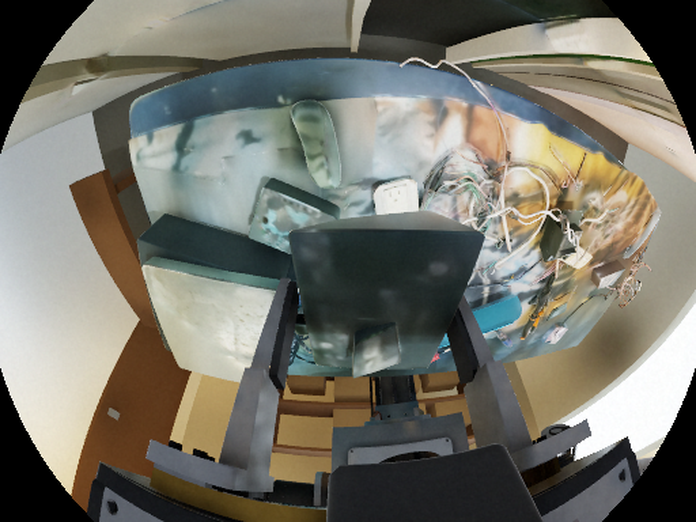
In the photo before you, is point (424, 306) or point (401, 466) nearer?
point (401, 466)

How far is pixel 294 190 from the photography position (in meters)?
0.322

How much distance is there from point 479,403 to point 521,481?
0.062m

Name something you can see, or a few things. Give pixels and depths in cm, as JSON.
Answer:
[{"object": "blue lamp casing", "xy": [496, 309], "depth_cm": 43.5}, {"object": "black electrical block", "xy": [551, 244], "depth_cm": 34.4}]

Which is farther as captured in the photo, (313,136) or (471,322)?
(313,136)

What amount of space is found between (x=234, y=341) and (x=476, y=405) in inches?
15.78

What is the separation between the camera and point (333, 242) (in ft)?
0.234

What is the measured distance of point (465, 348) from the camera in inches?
3.10

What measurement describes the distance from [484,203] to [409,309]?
315mm

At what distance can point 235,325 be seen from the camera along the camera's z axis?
35.1cm

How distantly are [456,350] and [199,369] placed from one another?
0.567 metres

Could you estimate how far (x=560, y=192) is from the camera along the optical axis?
307 mm

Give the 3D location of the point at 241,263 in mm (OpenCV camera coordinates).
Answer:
(-150, 3, 331)

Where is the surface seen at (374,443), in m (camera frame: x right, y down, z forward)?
(0.057, 0.396, 0.441)

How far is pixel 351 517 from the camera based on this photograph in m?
0.015

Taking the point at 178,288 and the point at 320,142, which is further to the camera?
the point at 178,288

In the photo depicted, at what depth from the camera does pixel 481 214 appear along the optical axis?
321 mm

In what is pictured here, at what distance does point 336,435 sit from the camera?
47.1cm
